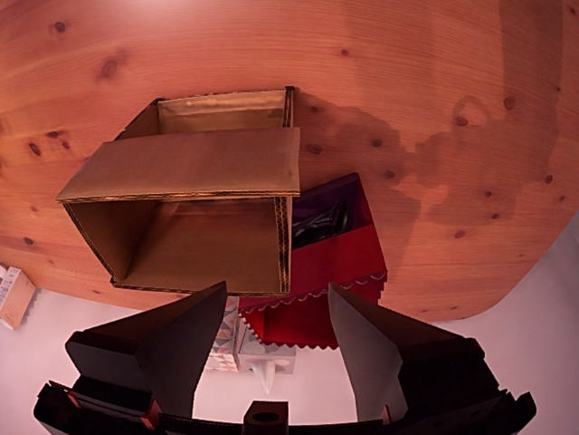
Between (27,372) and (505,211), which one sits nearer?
(505,211)

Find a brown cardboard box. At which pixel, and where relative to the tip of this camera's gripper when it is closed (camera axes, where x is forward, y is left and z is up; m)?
(206, 220), offset (0.123, 0.072, 0.032)

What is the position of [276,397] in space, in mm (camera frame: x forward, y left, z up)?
(522, 27, -373)

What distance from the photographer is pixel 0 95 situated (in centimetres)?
23.7

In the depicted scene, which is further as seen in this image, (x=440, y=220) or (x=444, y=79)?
(x=440, y=220)

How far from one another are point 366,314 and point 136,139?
19.9cm

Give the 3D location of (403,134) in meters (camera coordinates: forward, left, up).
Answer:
(0.310, -0.132, 0.097)

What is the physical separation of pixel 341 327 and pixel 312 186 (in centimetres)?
26.2

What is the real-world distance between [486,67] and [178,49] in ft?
1.094

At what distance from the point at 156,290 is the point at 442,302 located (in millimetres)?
608

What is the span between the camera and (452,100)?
0.904ft

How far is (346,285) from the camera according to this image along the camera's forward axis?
0.244 metres

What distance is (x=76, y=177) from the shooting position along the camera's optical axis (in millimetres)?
161

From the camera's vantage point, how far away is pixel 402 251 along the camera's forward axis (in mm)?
454

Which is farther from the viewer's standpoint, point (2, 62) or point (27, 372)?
point (27, 372)

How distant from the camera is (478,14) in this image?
0.666 ft

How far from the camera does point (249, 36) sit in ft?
0.783

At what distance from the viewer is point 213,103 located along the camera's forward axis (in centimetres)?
27.3
